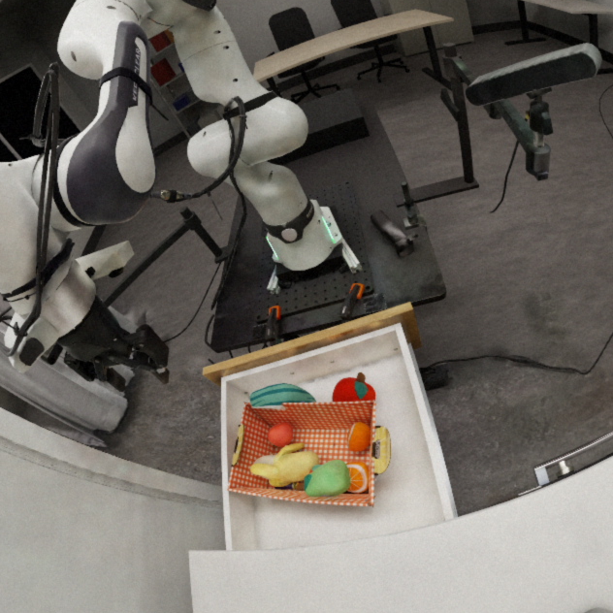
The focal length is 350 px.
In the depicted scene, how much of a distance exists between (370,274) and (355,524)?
54.1 cm

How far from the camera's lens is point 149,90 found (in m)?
0.307

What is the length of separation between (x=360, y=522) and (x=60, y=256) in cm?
61.1

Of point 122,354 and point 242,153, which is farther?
point 242,153

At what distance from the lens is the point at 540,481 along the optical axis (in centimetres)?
54.6

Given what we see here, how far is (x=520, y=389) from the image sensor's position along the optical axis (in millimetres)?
1183

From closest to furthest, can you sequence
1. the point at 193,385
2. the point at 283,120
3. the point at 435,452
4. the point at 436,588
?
1. the point at 436,588
2. the point at 435,452
3. the point at 283,120
4. the point at 193,385

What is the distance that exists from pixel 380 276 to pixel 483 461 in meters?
0.849

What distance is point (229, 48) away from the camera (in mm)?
494

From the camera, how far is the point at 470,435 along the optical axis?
46.23 inches

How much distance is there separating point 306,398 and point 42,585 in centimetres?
57.4

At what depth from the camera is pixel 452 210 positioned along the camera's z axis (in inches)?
72.45

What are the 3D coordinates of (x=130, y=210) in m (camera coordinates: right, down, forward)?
(-0.166, -0.090, 0.296)

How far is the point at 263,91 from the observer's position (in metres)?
0.552

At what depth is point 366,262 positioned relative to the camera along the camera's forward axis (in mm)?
839

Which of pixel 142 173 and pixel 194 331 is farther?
pixel 194 331

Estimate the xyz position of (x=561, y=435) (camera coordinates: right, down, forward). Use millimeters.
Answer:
(952, 480, 1013)
